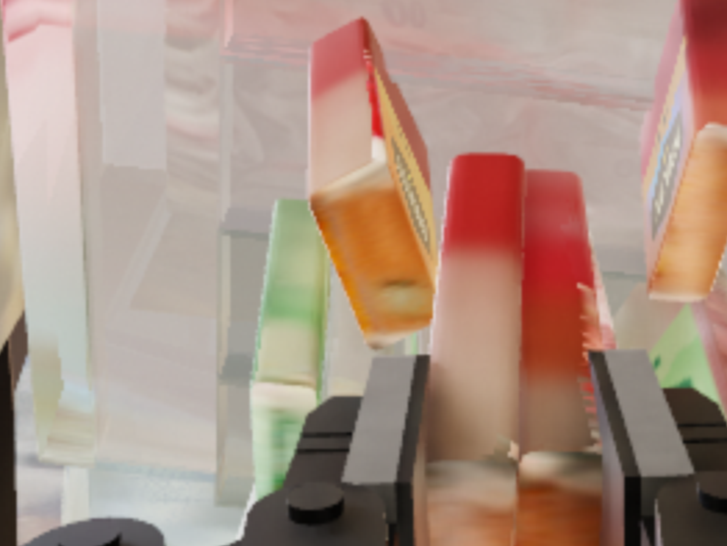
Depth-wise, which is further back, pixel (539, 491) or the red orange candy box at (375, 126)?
The red orange candy box at (375, 126), it's more distant.

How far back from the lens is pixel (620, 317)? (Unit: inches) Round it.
Its depth is about 12 in.

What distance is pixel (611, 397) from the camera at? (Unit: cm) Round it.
Around 14 cm.

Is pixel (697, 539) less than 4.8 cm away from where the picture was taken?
nope

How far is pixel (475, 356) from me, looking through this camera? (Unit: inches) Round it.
Its depth is about 6 in.

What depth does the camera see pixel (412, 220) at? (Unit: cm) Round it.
About 23 cm.

